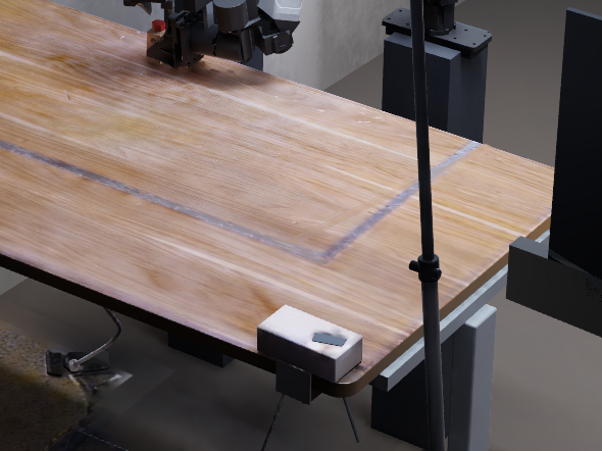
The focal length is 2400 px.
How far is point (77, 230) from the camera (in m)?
3.796
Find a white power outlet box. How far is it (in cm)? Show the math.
Position in the image: (329, 343)
Edges: (261, 323), (359, 364)
Apparent size = √((359 - 261)² + (364 - 323)²) = 106 px
True size ≈ 15.3 cm
Depth = focal length × true size / apparent size = 2400 × 15.3 / 106 = 346.4 cm
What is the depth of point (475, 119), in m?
4.477
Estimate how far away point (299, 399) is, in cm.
346.9
